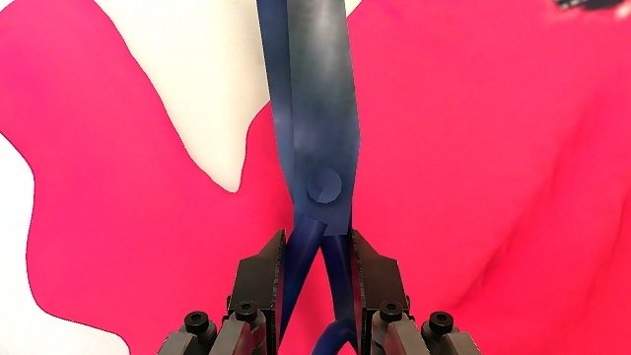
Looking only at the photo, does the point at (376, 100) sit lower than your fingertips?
No.
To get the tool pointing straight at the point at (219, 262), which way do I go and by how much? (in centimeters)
Roughly 5.0 centimetres to the left and 4.9 centimetres down.
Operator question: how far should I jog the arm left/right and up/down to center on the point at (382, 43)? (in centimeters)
That's 3.4 centimetres to the right and 5.2 centimetres up.
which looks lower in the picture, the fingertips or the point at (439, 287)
In the picture, the point at (439, 287) appears lower than the fingertips.
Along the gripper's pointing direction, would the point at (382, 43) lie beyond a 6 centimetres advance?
yes
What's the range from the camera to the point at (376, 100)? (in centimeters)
29.9 centimetres from the camera.
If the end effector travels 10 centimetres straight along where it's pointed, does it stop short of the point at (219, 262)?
no
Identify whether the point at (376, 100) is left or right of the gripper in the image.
Right, no doubt.
